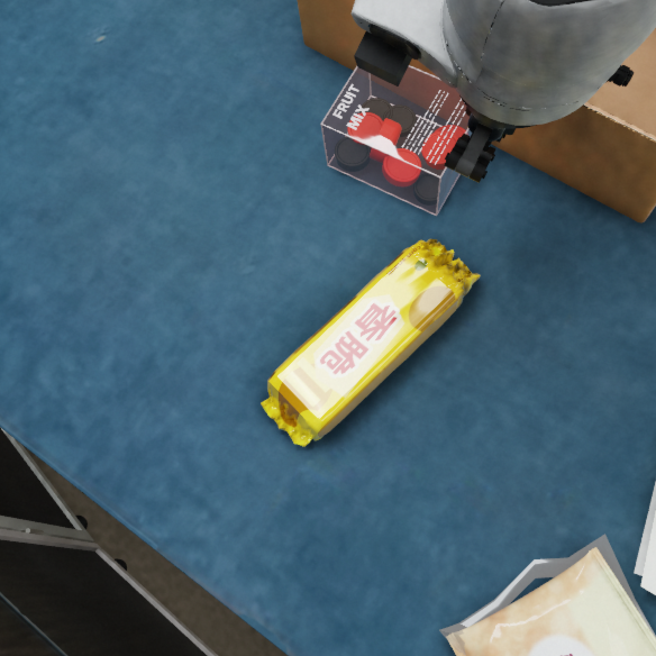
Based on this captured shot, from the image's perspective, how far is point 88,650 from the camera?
0.874 metres

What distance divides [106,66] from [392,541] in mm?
516

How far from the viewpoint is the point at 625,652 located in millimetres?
571

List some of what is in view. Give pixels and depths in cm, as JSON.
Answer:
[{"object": "yellow snack packet", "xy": [322, 373], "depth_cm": 63.1}]

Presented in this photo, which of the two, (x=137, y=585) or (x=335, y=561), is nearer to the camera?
(x=335, y=561)

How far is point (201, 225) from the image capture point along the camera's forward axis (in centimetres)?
72.2

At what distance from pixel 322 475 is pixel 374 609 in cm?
10.6

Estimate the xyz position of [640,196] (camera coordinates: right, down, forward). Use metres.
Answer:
(0.251, -0.106, 0.657)

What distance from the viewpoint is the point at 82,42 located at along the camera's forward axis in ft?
2.600

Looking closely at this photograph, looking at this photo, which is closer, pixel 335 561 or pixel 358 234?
pixel 335 561

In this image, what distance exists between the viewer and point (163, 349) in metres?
0.690

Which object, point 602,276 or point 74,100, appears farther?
point 74,100

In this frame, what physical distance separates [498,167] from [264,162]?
208 mm

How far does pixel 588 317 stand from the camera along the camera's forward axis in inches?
26.39

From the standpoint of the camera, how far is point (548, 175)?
2.333ft

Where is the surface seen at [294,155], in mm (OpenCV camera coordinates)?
(-30, -156, 736)

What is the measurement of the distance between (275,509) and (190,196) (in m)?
0.288

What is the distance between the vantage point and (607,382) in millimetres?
653
